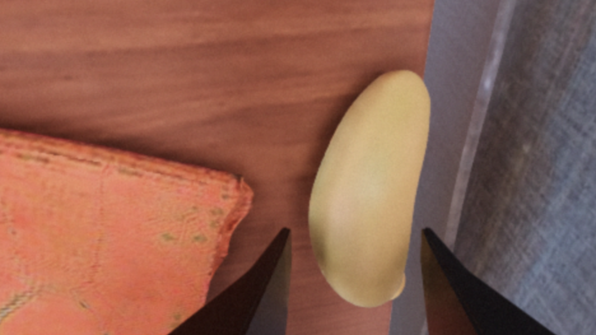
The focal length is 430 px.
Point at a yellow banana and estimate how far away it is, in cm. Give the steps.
Pixel: (367, 215)
Endpoints: (315, 177), (416, 193)
Size in pixels = √((416 - 315)² + (193 - 177)²) = 102 px
True size ≈ 3.0 cm
Distance = focal length × true size / size in pixels = 430 × 3.0 / 102 = 12.6 cm
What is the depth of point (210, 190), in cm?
12.8
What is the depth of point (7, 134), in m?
0.107
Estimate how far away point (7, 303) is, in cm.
13.6
